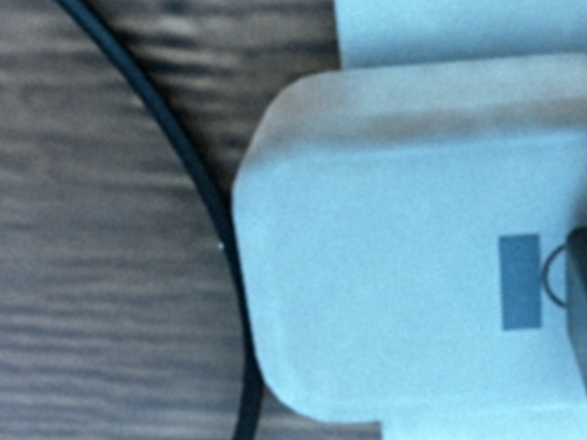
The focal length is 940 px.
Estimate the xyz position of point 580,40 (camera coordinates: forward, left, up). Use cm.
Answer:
(13.1, -4.1, 2.6)

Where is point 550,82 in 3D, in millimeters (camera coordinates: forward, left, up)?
(115, -32, 17)

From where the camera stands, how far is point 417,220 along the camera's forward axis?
0.111m

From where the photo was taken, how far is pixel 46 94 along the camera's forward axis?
175mm

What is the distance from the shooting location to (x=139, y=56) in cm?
17.0

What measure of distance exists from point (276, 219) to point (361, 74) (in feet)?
0.092

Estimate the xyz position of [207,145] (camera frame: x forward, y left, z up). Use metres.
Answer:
(0.175, 0.015, 0.013)

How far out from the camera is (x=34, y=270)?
189 mm

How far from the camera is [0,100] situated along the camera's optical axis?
0.579 ft

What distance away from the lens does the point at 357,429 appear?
0.196 m

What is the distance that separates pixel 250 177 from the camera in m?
0.112

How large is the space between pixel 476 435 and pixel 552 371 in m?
0.046

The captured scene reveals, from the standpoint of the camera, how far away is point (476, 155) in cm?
10.7

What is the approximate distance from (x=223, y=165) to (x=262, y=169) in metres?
0.066

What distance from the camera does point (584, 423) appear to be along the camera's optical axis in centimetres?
15.6
